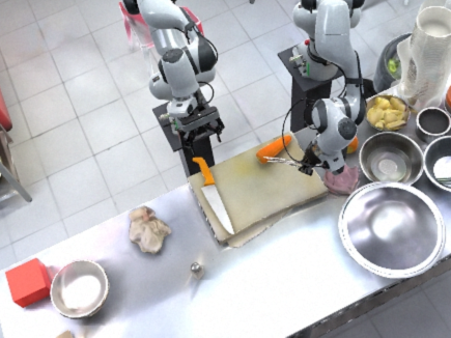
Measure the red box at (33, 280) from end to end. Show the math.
Physical size ≈ 14.4 cm
Edges: (10, 291), (48, 274)
Size in the image = √((48 - 10)² + (291 - 274)²) = 42 px
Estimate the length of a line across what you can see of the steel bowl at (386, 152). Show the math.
Physical size ≈ 23.6 cm
Edges: (358, 154), (423, 160)
Size in the image = √((423 - 358)² + (160 - 154)²) = 65 px
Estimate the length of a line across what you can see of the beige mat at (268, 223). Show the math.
Physical size ≈ 26.5 cm
Edges: (230, 246), (290, 211)
Size in the image = √((290 - 230)² + (246 - 211)²) = 69 px
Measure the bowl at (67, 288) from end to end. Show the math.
Physical size ≈ 21.0 cm
Edges: (65, 316), (92, 261)
Size in the image = √((92 - 65)² + (316 - 261)²) = 61 px
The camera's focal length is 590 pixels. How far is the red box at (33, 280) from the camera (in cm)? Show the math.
Depth = focal length × physical size / size in the image = 590 × 14.4 / 42 = 202.3 cm
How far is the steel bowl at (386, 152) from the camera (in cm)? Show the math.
Depth = focal length × physical size / size in the image = 590 × 23.6 / 65 = 214.2 cm
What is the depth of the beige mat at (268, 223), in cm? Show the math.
Depth = focal length × physical size / size in the image = 590 × 26.5 / 69 = 226.6 cm
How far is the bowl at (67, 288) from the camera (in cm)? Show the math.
Depth = focal length × physical size / size in the image = 590 × 21.0 / 61 = 203.1 cm
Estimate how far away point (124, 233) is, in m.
2.27
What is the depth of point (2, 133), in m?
3.44
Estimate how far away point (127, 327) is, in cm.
208.7
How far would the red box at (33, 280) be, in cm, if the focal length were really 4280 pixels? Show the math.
Depth = focal length × physical size / size in the image = 4280 × 14.4 / 42 = 1467.4 cm
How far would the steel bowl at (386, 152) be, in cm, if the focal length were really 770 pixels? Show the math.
Depth = focal length × physical size / size in the image = 770 × 23.6 / 65 = 279.6 cm
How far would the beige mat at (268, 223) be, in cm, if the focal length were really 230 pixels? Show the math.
Depth = focal length × physical size / size in the image = 230 × 26.5 / 69 = 88.3 cm
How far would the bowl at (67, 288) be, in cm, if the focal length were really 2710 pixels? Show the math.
Depth = focal length × physical size / size in the image = 2710 × 21.0 / 61 = 933.0 cm
